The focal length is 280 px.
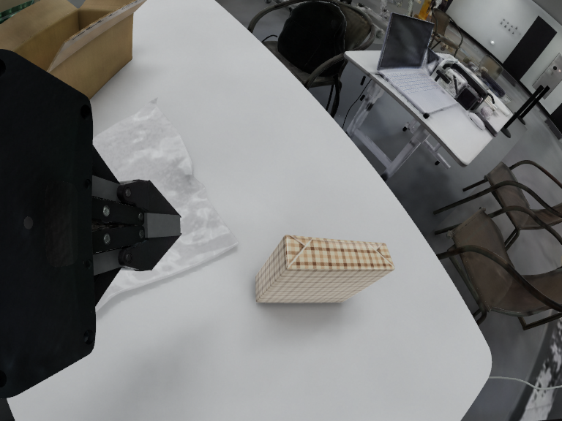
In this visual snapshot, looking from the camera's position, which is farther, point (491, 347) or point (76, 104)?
point (491, 347)

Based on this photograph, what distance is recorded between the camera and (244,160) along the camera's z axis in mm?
384

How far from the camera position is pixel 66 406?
17.1 centimetres

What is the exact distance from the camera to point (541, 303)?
71.4cm

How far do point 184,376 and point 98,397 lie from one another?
9.3 cm

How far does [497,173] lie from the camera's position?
1.336 m

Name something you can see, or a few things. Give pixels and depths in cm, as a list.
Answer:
- backpack (310, 21): 110.6 cm
- beige plaid box (314, 270): 21.5 cm
- laptop (399, 58): 90.8 cm
- chair (506, 294): 92.4 cm

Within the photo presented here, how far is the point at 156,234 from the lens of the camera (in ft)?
0.435

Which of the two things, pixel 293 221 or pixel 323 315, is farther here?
pixel 293 221

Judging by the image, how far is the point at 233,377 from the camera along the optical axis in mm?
243

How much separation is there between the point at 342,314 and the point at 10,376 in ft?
1.040

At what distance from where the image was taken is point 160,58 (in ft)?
1.511

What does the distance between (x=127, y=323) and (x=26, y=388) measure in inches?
9.15

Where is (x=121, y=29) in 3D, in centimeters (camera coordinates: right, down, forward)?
(-26.7, -30.3, 35.1)

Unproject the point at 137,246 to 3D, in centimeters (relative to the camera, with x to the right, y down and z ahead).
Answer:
(-6.5, 1.6, 11.7)

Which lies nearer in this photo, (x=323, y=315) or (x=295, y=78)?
(x=323, y=315)

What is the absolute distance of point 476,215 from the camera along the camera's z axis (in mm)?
1089

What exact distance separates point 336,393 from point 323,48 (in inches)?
50.37
